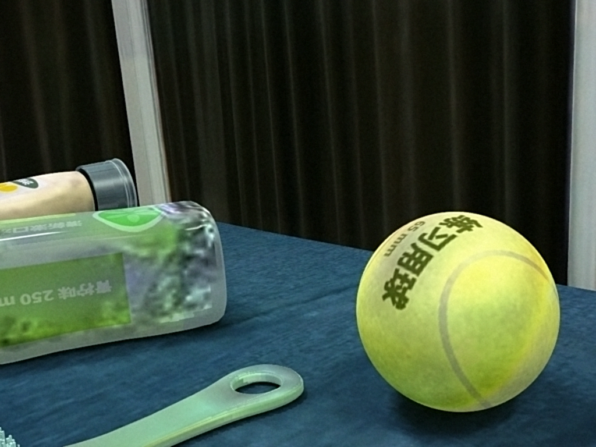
The span of the tennis ball from edge to edge is 2.4 inches.
In this image, the depth of the tennis ball is roughly 7.9 inches.
The distance from the brush @ (219, 407) to the clear bottle @ (75, 298) is 3.8 inches.
Of the two, the brush and the clear bottle @ (75, 298), the farther is the clear bottle.
